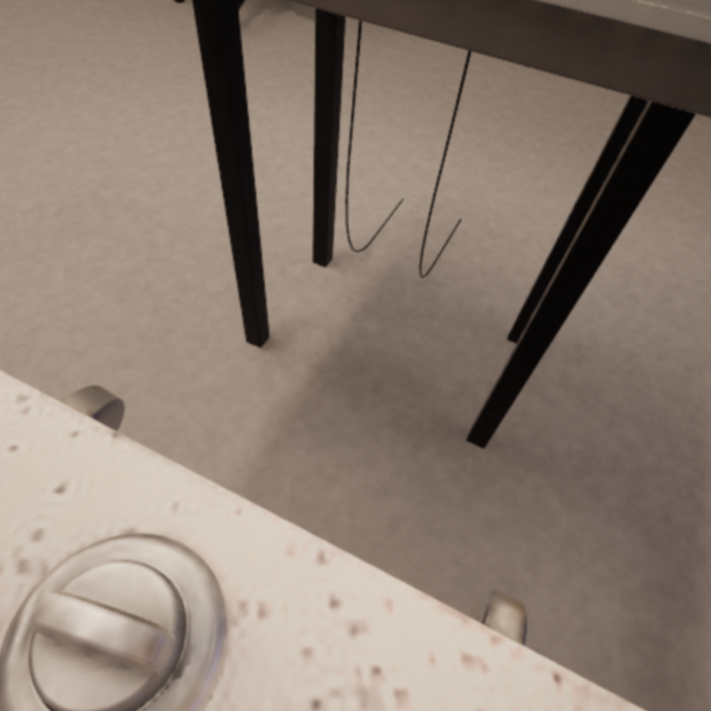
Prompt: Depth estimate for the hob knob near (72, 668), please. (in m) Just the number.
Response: 0.108

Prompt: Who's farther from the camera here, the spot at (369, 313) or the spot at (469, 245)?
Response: spot at (469, 245)

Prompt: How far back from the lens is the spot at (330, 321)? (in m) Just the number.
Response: 1.013

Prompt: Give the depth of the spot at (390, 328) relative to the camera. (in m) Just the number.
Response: 1.014

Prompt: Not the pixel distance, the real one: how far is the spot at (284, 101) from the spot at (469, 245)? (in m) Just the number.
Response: 0.817

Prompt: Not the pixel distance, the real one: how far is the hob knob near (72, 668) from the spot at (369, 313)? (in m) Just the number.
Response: 0.948

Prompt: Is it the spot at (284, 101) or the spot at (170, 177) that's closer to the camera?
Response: spot at (170, 177)

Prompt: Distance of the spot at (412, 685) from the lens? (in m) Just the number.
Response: 0.120

